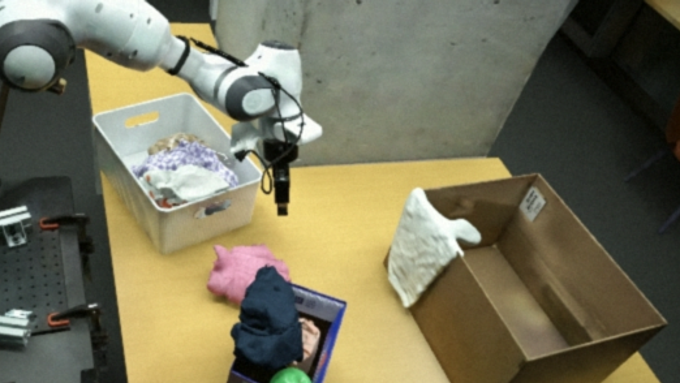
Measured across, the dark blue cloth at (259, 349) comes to 0.11 m.
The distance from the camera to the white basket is 1.69 m.
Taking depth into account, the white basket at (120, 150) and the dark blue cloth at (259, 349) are 0.87 m apart.
